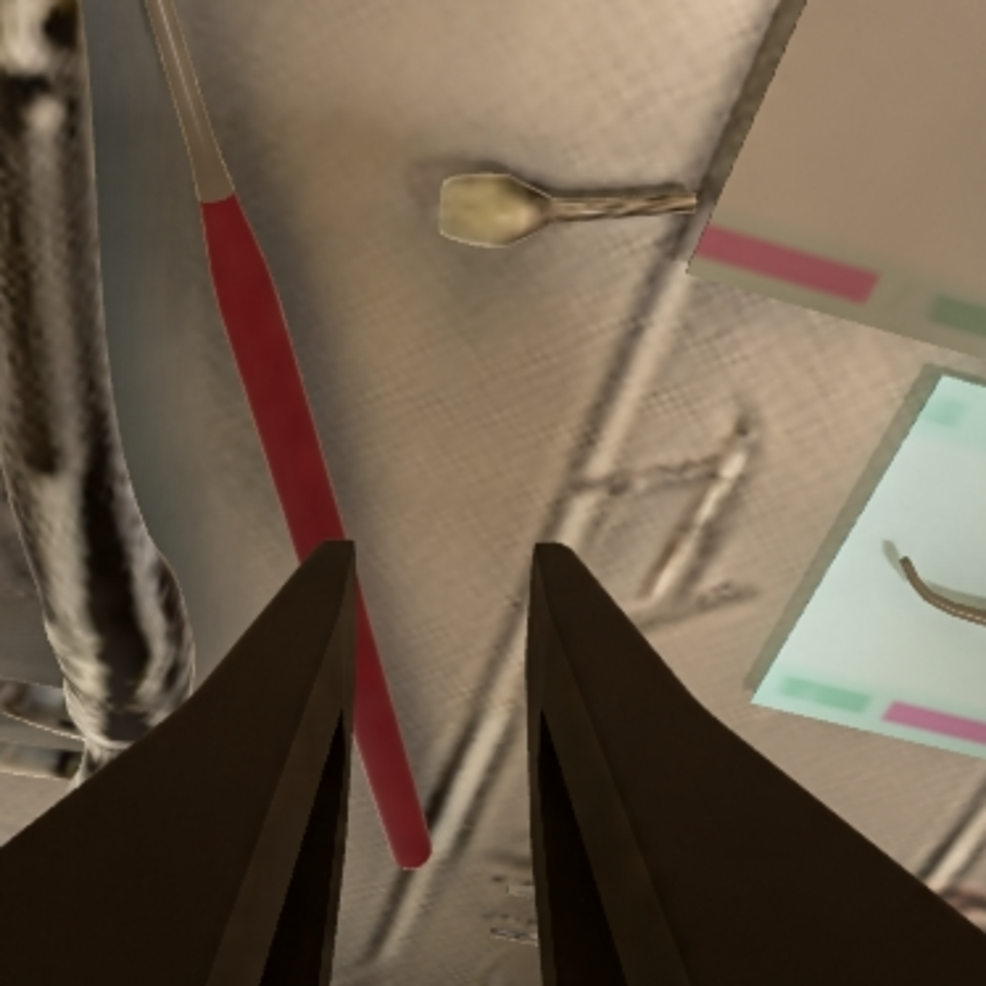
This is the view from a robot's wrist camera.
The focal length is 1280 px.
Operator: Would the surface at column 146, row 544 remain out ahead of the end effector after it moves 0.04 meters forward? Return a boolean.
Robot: False
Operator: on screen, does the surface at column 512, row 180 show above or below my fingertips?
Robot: Above
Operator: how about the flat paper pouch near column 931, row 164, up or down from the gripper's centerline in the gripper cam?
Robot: up
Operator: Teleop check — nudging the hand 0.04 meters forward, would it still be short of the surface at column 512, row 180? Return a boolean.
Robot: False
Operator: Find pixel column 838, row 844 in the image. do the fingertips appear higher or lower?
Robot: Higher
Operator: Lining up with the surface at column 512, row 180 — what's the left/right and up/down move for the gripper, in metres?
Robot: right: 0.007, up: 0.031
